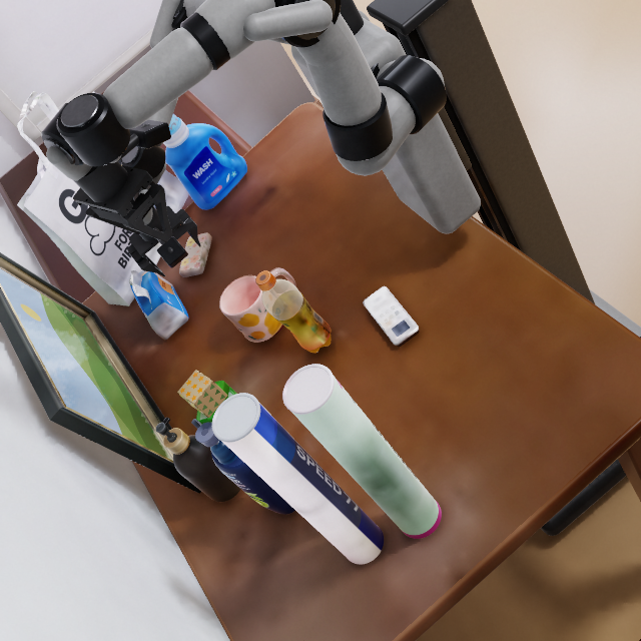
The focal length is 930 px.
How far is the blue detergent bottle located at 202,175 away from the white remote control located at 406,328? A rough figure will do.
0.7 m

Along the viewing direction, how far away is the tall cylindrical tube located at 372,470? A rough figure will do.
1.2 m

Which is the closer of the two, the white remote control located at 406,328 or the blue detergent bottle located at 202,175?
the white remote control

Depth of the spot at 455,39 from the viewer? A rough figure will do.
1.4 m

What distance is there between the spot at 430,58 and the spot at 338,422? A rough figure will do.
0.6 m

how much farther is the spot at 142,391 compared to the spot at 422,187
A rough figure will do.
0.3 m

